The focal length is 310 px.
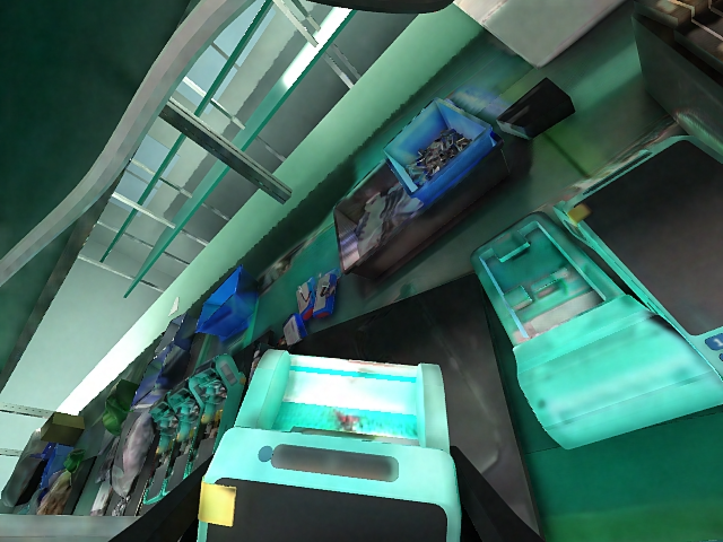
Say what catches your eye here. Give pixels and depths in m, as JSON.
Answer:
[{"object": "small black block", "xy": [539, 119], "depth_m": 0.331}, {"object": "blue bin", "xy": [240, 296], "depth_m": 0.638}, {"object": "black parts box", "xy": [493, 166], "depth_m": 0.329}, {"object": "open green terminal housing", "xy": [190, 407], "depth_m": 0.563}]

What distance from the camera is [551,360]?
0.17 m

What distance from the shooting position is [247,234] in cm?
102.8

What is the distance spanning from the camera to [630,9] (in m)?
0.34

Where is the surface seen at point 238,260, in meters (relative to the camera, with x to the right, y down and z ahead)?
(-0.382, -0.033, 0.953)

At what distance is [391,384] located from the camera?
5.51 inches

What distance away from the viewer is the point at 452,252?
0.35 m

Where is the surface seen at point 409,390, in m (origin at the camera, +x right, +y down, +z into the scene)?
(0.022, 0.054, 0.139)

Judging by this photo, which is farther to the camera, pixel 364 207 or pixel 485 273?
pixel 364 207

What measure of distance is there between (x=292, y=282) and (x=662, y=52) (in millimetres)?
556

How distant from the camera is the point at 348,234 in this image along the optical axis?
0.48 m

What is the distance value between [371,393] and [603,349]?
0.12 m

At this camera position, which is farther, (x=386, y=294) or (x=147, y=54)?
(x=147, y=54)

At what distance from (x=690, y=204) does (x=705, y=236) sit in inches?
0.81

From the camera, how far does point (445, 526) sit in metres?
0.08

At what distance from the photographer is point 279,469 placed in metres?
0.09

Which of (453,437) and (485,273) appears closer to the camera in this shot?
(453,437)

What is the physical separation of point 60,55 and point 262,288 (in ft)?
1.58
